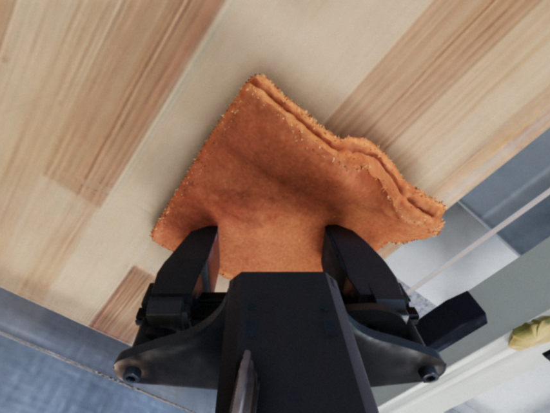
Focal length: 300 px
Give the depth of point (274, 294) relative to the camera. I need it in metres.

I'd estimate 0.072 m.

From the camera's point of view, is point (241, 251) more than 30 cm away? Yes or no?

No.

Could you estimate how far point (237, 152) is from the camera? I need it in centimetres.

Maybe 12.5 cm.

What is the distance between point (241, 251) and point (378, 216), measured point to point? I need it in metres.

0.067 m or so.

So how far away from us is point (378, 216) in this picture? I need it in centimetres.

Around 13.9 cm.

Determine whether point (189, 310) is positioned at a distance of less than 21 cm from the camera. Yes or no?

Yes.

